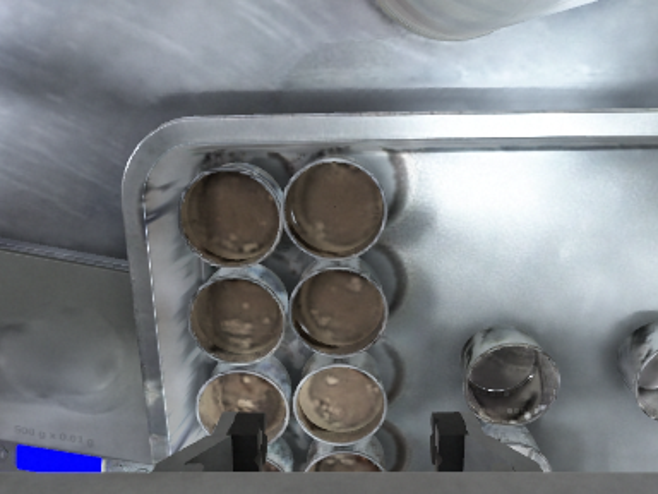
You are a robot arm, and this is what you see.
depth of the filled small cup located at x=244, y=230: 230 millimeters
pixel x=370, y=64 depth from viewpoint: 224 millimeters
closer one (pixel x=358, y=189, pixel x=410, y=415): pixel x=358, y=189
the filled small cup located at x=244, y=230 distance from pixel x=139, y=294: 48 millimeters
depth of pixel x=573, y=385: 263 millimeters
3D dist pixel x=370, y=64 to pixel x=410, y=415: 170 millimeters
lens-to-pixel x=139, y=294 distance: 216 millimeters
pixel x=358, y=189 to pixel x=604, y=313 dist: 132 millimeters
